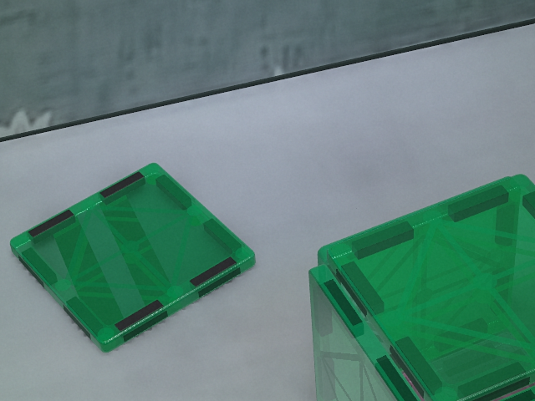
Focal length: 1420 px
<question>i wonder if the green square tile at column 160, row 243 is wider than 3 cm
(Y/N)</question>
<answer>Y</answer>
